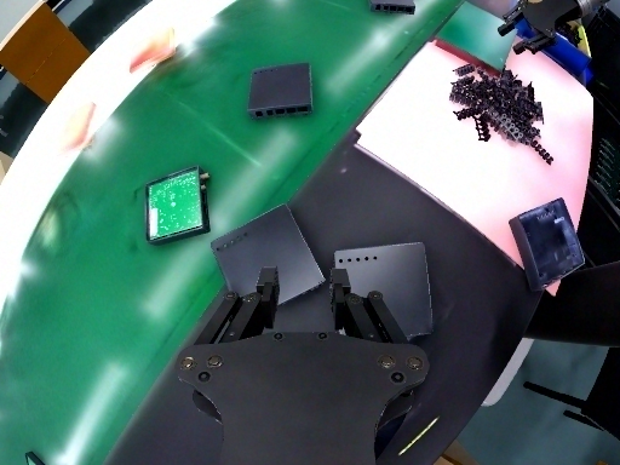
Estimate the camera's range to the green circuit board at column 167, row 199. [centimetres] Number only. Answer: 43.0
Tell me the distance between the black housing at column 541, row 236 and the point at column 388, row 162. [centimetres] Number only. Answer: 26.6
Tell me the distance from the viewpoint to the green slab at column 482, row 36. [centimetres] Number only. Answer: 40.8
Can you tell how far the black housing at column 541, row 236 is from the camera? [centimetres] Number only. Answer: 32.8
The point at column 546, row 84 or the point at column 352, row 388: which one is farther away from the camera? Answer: point at column 546, row 84
